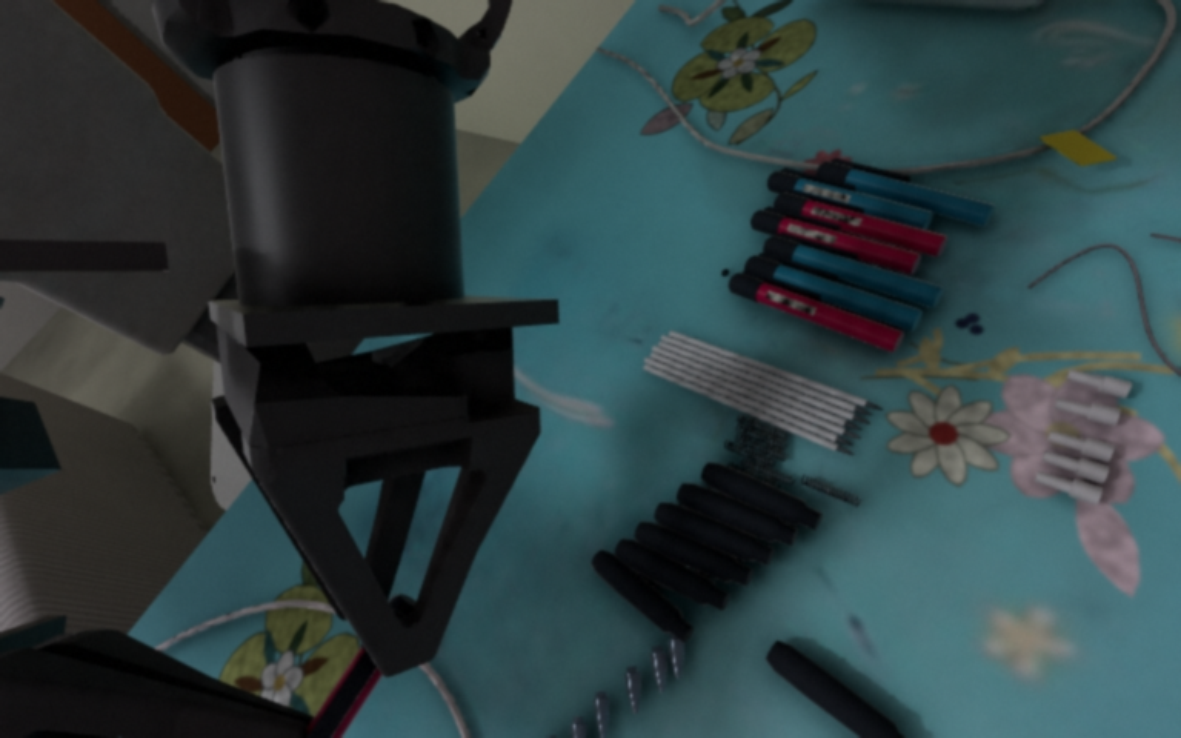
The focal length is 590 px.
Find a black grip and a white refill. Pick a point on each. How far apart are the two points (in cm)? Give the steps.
Black grip: pixel (723, 572), depth ≈ 23.3 cm
White refill: pixel (803, 388), depth ≈ 26.4 cm
Gap in the image plane ≈ 8.4 cm
Depth gap = 26.4 - 23.3 = 3.1 cm
Total distance = sqrt(gap in the image plane^2 + depth gap^2) = sqrt(8.4^2 + 3.1^2) = 9.0 cm
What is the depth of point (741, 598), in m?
0.236
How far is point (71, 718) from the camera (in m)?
0.145
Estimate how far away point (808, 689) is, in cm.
20.4
